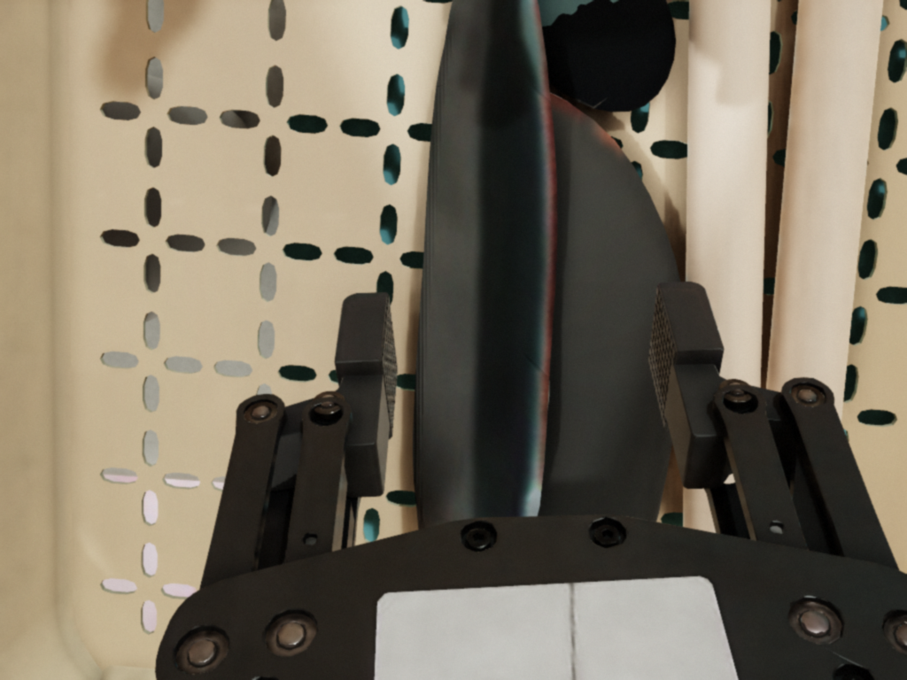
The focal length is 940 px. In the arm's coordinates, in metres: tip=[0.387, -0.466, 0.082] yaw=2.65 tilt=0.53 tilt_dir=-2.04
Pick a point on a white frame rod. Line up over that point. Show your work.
White frame rod: pixel (835, 75)
Going straight down, the gripper lands at: (514, 295)
Gap right in the image ≈ 0.076 m
Gap up in the image ≈ 0.049 m
Image right, in the arm's axes = (cos(yaw), sin(yaw)) = (cos(2.65), sin(2.65)) = (-0.882, 0.472)
Image up, in the arm's axes = (-sin(yaw), cos(yaw)) = (-0.472, -0.882)
Move = gap right · image right + gap up · image up = 0.076 · (-0.882, 0.472) + 0.049 · (-0.472, -0.882) = (-0.090, -0.007) m
New position = tip + move = (0.387, -0.466) + (-0.090, -0.007) = (0.297, -0.473) m
Length of the move = √((-0.090)² + (-0.007)²) = 0.090 m
Lined up before moving (within 0.02 m)? 0.090 ≥ 0.02, so no
